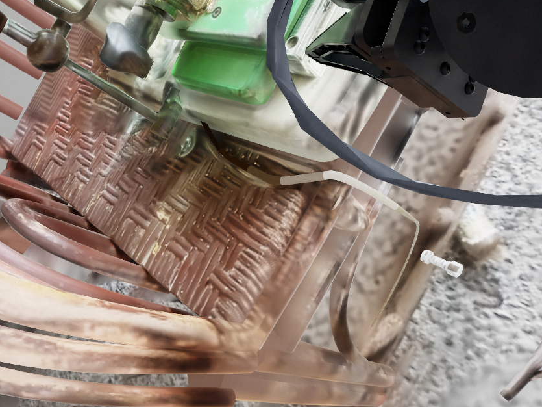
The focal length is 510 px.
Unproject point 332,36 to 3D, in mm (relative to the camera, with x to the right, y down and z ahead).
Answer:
(31, -85, 264)

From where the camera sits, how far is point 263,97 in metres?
0.388

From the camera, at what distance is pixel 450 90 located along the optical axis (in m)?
0.238

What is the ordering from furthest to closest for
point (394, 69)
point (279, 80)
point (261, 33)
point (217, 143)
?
point (217, 143)
point (261, 33)
point (394, 69)
point (279, 80)

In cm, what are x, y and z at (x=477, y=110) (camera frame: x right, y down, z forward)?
(9.6, -4.4, 25.1)

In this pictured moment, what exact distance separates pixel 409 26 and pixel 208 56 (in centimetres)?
22.8

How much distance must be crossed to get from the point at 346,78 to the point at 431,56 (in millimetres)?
148

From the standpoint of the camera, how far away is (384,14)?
0.780 ft

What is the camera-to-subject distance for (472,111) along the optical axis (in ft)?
0.815

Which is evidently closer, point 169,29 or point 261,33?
point 261,33

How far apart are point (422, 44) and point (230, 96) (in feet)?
0.669

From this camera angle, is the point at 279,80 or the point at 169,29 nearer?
the point at 279,80

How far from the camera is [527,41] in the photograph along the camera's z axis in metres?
0.130

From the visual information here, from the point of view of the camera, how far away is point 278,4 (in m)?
0.201

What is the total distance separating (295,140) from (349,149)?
0.206 meters

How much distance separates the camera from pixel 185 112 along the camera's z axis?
0.479 m

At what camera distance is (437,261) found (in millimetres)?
729

